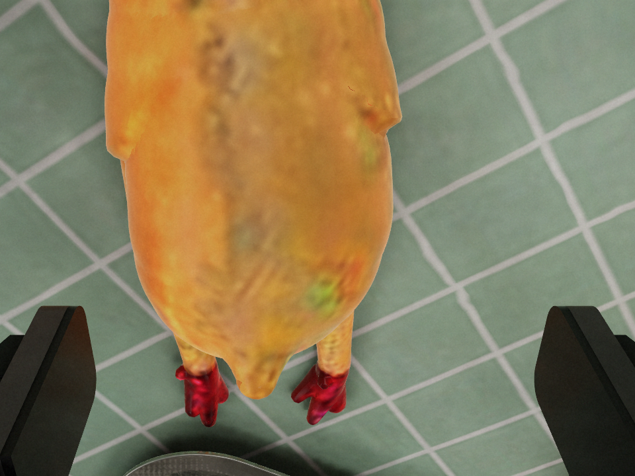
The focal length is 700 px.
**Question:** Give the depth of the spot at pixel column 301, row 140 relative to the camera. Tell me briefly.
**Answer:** Around 14.6 centimetres.

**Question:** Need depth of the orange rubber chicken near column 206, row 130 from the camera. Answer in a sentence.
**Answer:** It's 14.4 centimetres away.

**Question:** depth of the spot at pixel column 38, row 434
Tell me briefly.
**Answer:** Maybe 10.3 centimetres.

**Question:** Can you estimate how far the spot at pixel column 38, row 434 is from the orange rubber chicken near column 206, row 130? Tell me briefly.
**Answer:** Roughly 6.8 centimetres.

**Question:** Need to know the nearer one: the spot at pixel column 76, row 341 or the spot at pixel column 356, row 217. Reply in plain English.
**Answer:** The spot at pixel column 76, row 341, by the look of it.

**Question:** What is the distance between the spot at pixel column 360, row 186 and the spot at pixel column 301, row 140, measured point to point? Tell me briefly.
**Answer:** Around 1.9 centimetres, point to point.

